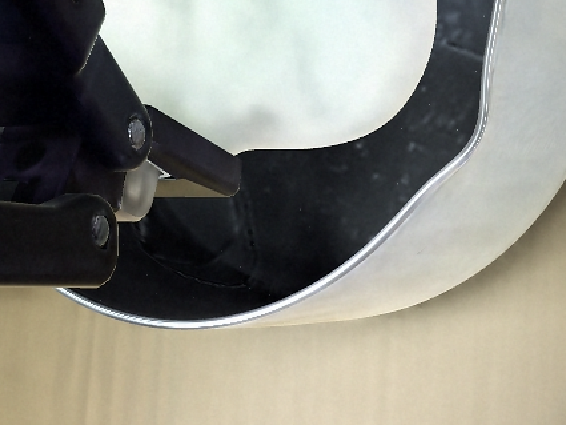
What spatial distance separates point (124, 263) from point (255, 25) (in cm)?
15.6

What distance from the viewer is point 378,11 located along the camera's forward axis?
24.8cm

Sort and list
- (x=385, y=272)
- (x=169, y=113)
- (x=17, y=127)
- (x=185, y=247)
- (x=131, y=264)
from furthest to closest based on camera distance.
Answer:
(x=185, y=247)
(x=131, y=264)
(x=385, y=272)
(x=169, y=113)
(x=17, y=127)

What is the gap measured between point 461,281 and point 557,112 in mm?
58

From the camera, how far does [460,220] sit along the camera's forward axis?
1.084 feet

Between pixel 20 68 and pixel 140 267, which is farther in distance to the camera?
pixel 140 267

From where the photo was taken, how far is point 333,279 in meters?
0.316

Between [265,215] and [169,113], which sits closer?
[169,113]

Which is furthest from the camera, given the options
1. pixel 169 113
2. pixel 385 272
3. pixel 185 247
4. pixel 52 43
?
pixel 185 247

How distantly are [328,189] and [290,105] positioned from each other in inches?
5.94

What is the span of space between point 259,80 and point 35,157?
1.80 inches

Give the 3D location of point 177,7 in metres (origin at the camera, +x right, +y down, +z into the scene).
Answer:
(-0.018, -0.035, 0.250)

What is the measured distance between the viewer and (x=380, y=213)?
0.396 metres

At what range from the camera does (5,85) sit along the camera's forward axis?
0.714ft

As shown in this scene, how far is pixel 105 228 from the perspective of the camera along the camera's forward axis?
22.0 centimetres

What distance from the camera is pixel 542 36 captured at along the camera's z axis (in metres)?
0.320

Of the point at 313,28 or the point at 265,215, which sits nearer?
the point at 313,28

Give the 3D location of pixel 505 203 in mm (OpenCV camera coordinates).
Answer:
(52, -2, 343)

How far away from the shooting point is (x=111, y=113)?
223 millimetres

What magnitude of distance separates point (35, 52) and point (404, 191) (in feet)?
0.646

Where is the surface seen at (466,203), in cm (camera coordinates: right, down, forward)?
(4.1, -0.2, 32.6)

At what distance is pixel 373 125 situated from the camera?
0.264 meters
